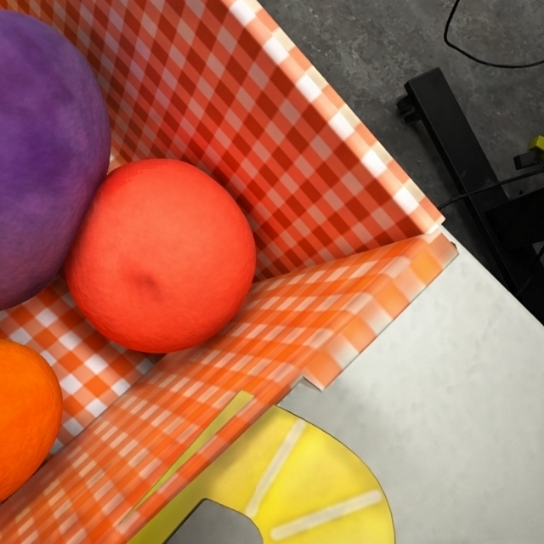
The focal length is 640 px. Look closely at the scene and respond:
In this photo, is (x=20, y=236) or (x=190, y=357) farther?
(x=190, y=357)

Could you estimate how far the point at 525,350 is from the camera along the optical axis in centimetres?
25.0

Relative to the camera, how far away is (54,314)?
0.698 feet

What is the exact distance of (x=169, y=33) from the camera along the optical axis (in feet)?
0.522

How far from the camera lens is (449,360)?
0.800 feet

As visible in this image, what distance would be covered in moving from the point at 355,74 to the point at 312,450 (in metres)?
1.156

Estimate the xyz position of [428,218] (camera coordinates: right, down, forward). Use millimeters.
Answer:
(35, -12, 141)

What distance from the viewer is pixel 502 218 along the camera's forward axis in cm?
107.5

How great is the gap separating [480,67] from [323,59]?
31.7cm

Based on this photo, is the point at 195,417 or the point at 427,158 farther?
the point at 427,158

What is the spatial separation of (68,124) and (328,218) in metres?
0.070

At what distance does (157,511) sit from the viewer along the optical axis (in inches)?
4.91

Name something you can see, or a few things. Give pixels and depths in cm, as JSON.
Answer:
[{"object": "red apple", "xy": [180, 263], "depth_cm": 16.8}]

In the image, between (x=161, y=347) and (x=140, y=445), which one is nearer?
(x=140, y=445)

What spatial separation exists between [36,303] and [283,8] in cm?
110.1

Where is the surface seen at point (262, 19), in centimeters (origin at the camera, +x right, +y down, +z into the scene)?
(-0.2, -5.5, 13.8)

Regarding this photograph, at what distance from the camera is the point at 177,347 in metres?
0.181

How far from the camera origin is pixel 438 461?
9.40 inches
